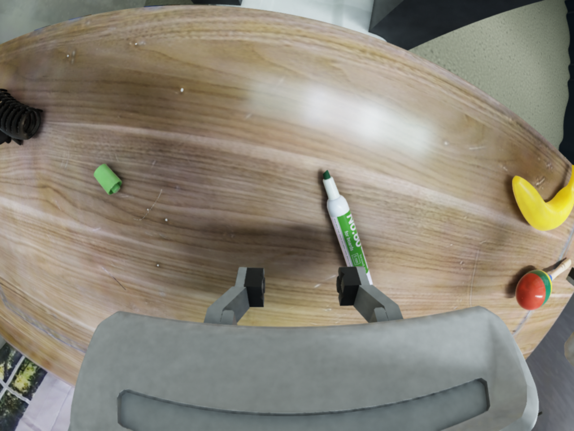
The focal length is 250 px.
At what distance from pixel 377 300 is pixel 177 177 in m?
0.175

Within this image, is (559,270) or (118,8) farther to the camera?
(118,8)

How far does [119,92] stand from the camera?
166mm

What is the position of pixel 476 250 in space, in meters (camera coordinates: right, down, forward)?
(0.215, 0.040, 0.230)

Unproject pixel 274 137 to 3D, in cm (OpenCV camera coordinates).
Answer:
(-1.0, -6.0, 18.6)

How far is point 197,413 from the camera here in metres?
0.065

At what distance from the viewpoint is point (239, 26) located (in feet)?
0.500

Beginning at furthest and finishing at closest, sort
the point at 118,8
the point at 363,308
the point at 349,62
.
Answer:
1. the point at 118,8
2. the point at 349,62
3. the point at 363,308

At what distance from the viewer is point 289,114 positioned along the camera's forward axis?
180 millimetres

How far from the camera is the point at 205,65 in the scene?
163mm

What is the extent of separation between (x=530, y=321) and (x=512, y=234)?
287 millimetres

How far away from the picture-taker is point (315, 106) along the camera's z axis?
0.583ft

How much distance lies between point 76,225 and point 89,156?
0.085m

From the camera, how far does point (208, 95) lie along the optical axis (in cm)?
17.2

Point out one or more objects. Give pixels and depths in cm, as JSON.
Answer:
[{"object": "colourful maraca", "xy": [533, 294], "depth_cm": 20.9}, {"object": "green marker cap", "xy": [112, 183], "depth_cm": 18.0}, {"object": "yellow banana", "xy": [529, 197], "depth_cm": 17.5}]

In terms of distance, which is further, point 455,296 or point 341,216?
point 455,296

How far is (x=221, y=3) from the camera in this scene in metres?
0.508
